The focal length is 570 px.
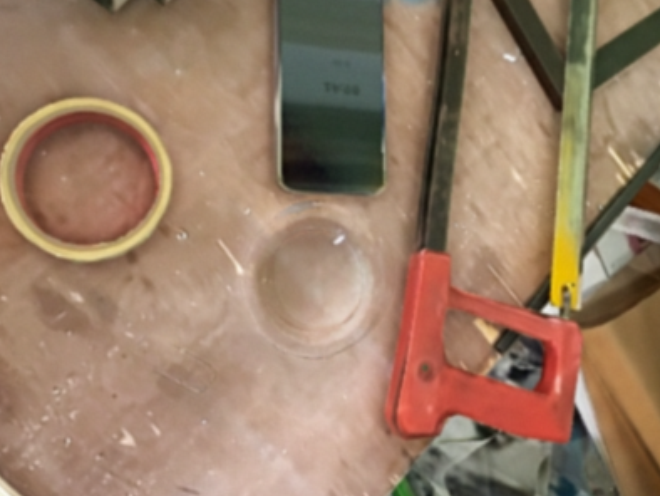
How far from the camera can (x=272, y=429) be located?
36.5cm

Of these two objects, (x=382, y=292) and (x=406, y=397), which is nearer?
(x=406, y=397)

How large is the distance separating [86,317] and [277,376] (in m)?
0.123

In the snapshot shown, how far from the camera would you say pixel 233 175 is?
14.41 inches

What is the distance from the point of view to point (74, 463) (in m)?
0.324

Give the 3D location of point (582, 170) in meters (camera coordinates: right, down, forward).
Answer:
(0.191, -0.060, 0.441)

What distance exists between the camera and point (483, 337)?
422 millimetres

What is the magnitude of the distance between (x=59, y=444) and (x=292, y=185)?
0.673ft

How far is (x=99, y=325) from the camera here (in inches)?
13.10

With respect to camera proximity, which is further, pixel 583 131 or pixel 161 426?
pixel 583 131

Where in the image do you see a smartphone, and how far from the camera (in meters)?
(352, 144), 0.385 meters

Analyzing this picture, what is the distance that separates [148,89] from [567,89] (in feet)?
1.031

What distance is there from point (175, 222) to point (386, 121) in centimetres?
16.6

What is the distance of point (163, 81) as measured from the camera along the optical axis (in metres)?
0.354

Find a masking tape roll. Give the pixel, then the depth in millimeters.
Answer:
(34,129), 303 millimeters

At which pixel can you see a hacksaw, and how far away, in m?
(429, 376), 0.379 m

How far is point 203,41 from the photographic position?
365 mm

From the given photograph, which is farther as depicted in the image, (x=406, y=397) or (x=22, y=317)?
(x=406, y=397)

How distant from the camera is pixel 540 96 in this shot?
17.91 inches

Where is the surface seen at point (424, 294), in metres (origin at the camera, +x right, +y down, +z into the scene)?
(0.062, 0.030, 0.383)
